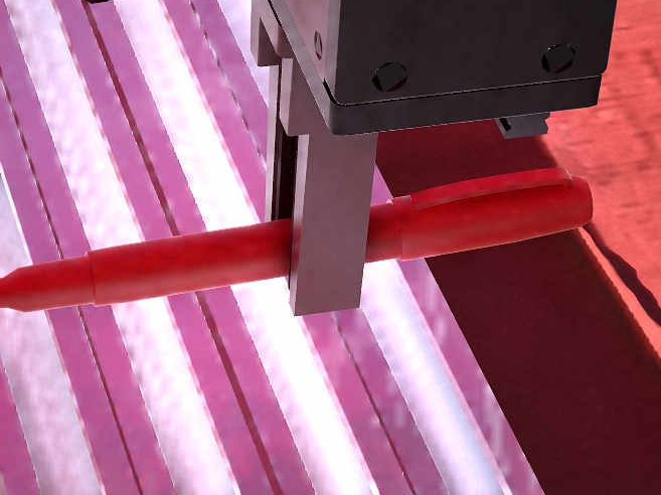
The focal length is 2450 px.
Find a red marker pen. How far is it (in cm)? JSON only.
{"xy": [226, 263], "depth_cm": 47.4}
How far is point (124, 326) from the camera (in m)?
0.536
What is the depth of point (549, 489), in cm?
55.7
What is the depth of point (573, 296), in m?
0.611
